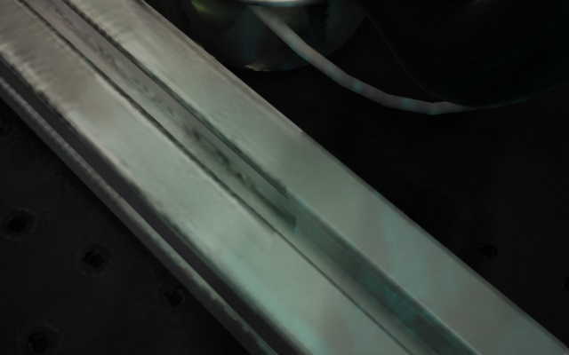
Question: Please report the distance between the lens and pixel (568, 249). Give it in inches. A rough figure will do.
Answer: 7

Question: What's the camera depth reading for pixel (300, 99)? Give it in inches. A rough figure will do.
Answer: 8

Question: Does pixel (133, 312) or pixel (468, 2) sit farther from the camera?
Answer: pixel (133, 312)

